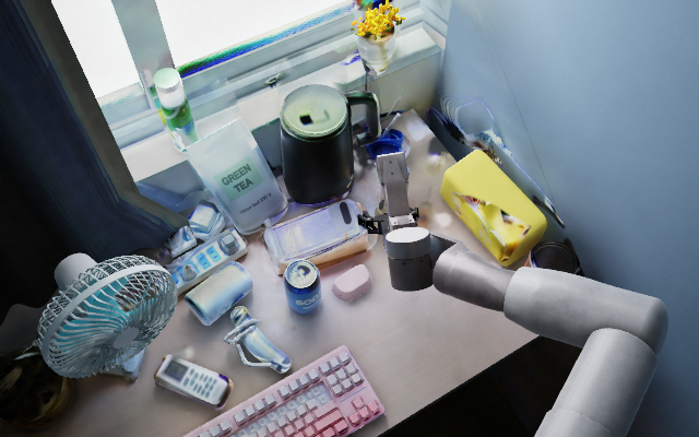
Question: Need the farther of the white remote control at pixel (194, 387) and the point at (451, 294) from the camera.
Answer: the white remote control at pixel (194, 387)

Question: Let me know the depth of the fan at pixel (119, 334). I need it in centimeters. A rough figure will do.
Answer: 107 cm

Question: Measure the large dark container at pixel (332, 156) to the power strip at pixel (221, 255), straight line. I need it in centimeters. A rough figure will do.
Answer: 29 cm

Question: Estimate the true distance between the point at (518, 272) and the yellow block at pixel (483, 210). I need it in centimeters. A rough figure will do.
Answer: 40 cm

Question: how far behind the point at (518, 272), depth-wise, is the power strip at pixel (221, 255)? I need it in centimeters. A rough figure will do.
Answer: 41 cm

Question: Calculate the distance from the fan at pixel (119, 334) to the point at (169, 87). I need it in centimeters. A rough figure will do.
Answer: 41 cm

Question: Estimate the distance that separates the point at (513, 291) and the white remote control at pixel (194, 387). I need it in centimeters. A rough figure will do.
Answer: 61 cm

